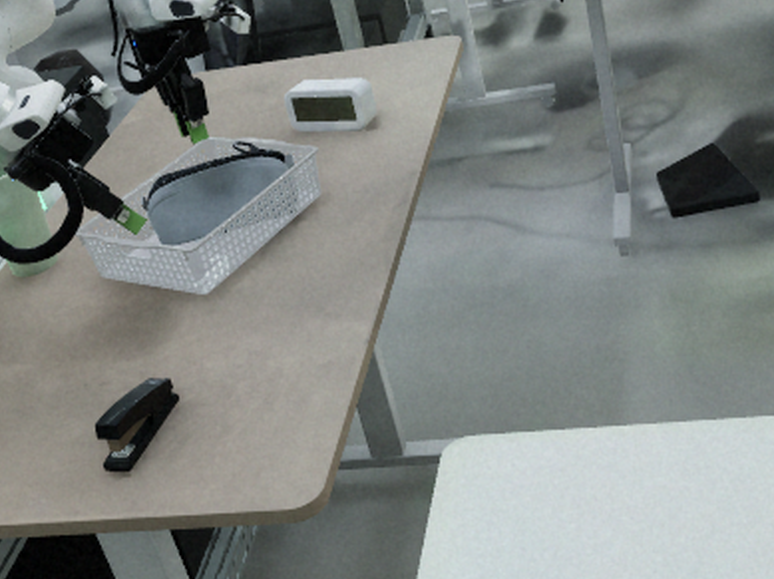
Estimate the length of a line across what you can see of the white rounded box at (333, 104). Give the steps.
Physical size ~ 14.8 cm
Edge pixels: (285, 104), (376, 104)
Size in the image = 376 - 285 = 91 px
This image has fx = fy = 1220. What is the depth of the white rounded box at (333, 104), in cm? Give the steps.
Depth = focal length * physical size / size in the image = 1220 * 14.8 / 91 = 198.4 cm
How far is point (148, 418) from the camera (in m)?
1.33
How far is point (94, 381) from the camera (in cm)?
143.8
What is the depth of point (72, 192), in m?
1.39
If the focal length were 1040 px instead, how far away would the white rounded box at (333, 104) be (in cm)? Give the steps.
Depth = focal length * physical size / size in the image = 1040 * 14.8 / 91 = 169.1 cm
